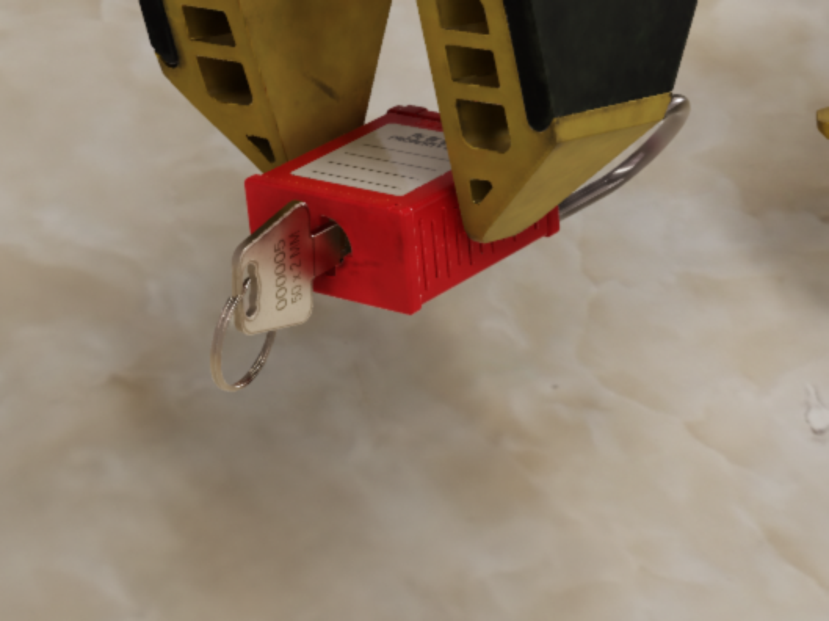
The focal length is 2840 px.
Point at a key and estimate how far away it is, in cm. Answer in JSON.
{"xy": [273, 301], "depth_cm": 50.6}
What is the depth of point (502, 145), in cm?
50.0
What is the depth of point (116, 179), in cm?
69.7
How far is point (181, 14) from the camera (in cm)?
52.9
